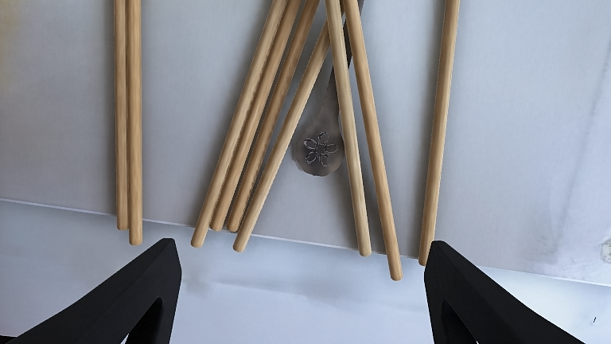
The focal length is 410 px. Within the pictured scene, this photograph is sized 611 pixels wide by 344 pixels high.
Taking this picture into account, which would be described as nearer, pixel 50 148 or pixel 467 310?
pixel 467 310

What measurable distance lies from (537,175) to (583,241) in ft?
0.160

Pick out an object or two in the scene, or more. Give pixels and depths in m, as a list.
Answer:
- fork (314, 147): 0.220 m
- chopstick (349, 10): 0.191 m

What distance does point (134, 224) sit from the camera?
226 millimetres

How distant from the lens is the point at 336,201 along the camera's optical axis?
229mm

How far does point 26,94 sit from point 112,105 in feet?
0.152

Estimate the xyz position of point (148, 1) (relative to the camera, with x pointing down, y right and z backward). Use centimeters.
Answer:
(-8.8, -8.1, -21.0)

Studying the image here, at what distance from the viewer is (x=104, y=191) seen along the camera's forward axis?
0.229 meters

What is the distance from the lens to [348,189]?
0.746 ft

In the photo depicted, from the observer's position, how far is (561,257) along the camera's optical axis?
233 millimetres

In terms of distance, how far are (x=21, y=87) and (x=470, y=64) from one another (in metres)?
0.240

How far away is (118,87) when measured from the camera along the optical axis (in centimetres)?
21.2

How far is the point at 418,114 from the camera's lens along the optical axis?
0.719ft

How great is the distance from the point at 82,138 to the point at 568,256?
28.1 centimetres

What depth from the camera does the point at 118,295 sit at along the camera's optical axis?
0.251 feet

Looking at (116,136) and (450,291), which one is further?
(116,136)

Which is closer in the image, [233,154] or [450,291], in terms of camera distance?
[450,291]

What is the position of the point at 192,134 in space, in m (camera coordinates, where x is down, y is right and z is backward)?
(-0.021, -0.062, -0.223)
